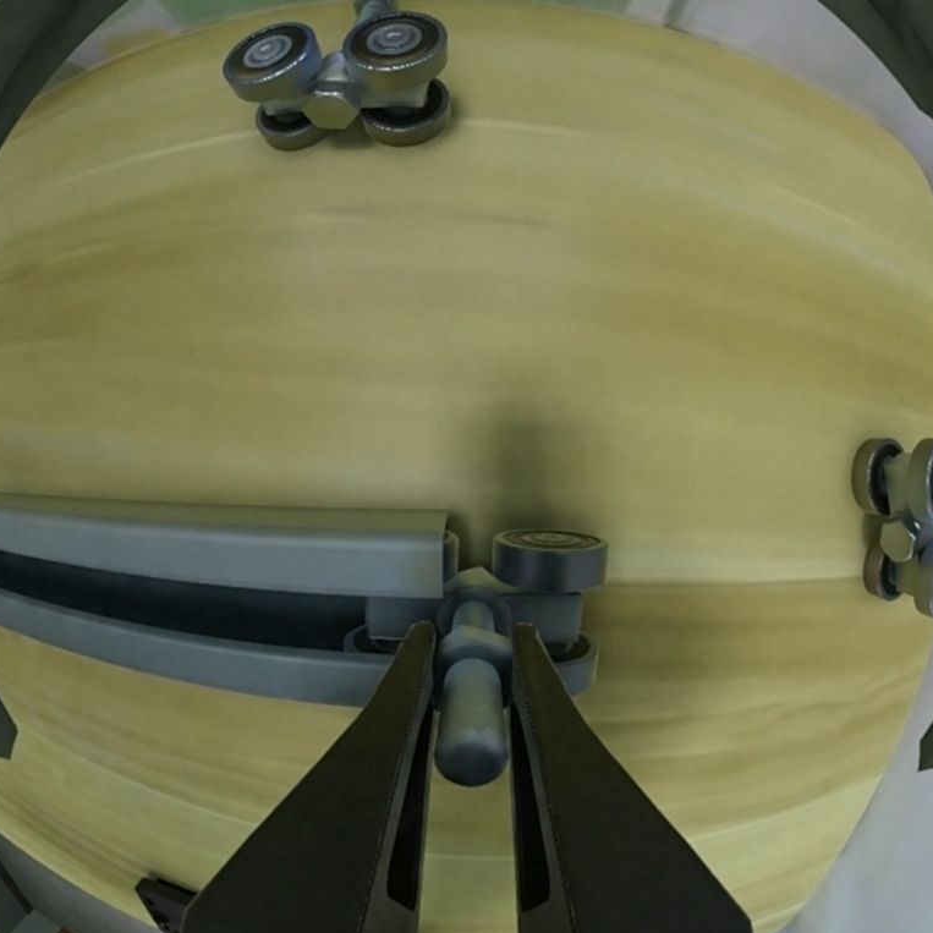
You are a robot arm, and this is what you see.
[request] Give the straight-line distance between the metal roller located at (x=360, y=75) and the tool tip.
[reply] 17.0 centimeters
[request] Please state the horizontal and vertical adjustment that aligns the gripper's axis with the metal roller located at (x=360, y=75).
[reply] left: 3.8 centimeters / up: 13.6 centimeters
